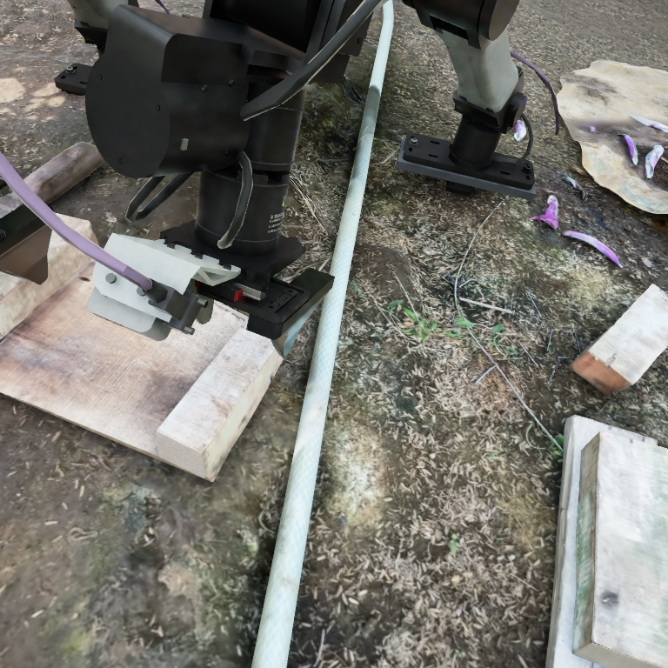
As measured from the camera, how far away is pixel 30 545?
15.35 inches

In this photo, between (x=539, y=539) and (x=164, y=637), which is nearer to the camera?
(x=164, y=637)

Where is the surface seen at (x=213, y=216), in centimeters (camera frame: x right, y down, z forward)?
(-7.6, -7.4, 33.3)

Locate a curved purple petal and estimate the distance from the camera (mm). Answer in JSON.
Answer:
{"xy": [596, 243], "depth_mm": 797}

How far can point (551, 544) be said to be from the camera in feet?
1.60

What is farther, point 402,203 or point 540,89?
point 540,89

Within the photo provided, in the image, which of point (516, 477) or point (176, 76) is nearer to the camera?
point (176, 76)

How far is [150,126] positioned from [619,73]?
1.35 metres

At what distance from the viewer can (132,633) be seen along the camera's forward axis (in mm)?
362

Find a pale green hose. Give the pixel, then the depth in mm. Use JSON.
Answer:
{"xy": [280, 612], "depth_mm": 383}

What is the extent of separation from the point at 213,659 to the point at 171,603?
48 mm

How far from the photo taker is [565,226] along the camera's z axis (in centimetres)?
83.4

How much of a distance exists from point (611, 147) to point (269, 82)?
35.62 inches

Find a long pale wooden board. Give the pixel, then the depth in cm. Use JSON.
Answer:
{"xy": [566, 595], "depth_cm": 44.5}

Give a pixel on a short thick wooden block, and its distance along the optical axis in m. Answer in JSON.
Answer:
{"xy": [627, 364], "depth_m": 0.590}

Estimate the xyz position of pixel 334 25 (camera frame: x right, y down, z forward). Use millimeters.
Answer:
(0, -156, 269)

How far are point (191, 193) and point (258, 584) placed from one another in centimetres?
47.8

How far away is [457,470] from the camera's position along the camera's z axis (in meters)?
0.53

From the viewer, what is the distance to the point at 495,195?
2.757 feet

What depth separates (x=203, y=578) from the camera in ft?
1.29

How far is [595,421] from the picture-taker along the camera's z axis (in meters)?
0.56
